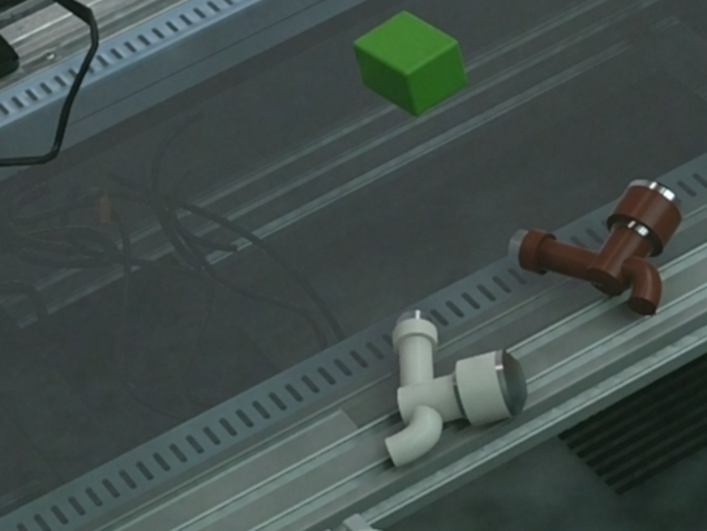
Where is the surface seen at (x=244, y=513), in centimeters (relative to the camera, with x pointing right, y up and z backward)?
(-6.1, -13.9, -181.8)

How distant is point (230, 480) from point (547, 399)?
18.7 cm

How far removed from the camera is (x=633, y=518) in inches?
83.80

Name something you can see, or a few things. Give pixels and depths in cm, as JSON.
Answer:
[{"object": "dark red faucet", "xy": [645, 228], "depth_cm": 188.4}, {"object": "green box", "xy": [393, 50], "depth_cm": 206.3}, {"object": "white faucet", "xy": [481, 380], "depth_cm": 180.9}]

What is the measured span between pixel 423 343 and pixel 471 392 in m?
0.062

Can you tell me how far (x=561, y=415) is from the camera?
1.856 meters

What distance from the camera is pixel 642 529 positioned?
211.9cm

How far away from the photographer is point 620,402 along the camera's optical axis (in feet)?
7.259

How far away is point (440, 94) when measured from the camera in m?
2.066

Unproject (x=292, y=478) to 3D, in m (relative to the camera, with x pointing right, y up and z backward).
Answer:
(-0.035, -0.121, -1.844)

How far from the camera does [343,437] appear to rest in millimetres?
1850

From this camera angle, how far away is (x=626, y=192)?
1.899m

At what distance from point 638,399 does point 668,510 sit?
11.4 centimetres

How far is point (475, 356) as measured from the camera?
1827 millimetres
